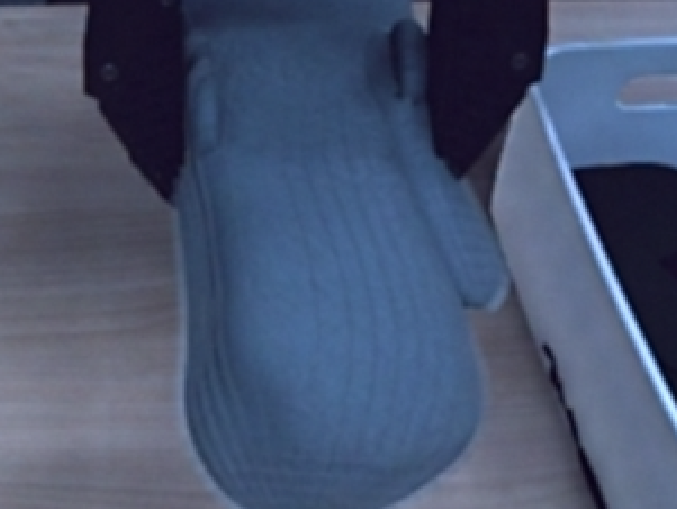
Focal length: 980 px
**Question:** How much distance lies between the black glove near (597, 496) and the grey mitten near (374, 368), point to point? Report lengths in inches. Format: JSON
**Answer:** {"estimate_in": 7.7}

**Question:** What's the distance to the grey mitten near (374, 368) from the camera position? Report lengths in inches. Format: JSON
**Answer:** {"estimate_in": 10.0}

**Question:** How far off is the surface at (606, 485) from whoever took this picture? Report lengths in inches. Format: JSON
**Answer:** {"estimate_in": 15.9}

**Question:** How far is the black glove near (597, 496) from me, looking through this camera? Report lengths in inches. Format: JSON
**Answer:** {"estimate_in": 16.2}

**Question:** How far do you reckon the surface at (606, 485) is from the surface at (549, 104)? Report lengths in inches. Format: JSON
**Answer:** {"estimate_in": 7.4}

